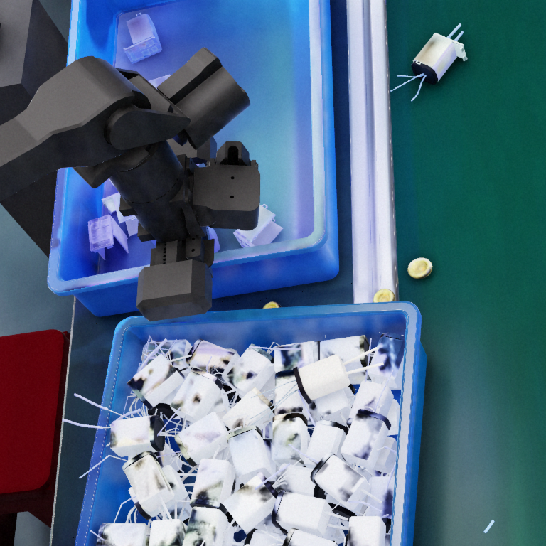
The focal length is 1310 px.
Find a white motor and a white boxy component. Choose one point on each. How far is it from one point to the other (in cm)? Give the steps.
White motor: at (330, 370), depth ≈ 113.4 cm
White boxy component: at (157, 384), depth ≈ 117.4 cm
Difference across the image ≈ 15.7 cm
Depth difference = 117.4 - 113.4 = 4.0 cm
Straight-line distance = sqrt(difference across the image^2 + depth difference^2) = sqrt(15.7^2 + 4.0^2) = 16.2 cm
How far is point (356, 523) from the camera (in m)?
1.061
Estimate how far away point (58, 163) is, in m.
1.002
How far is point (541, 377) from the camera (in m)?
1.170
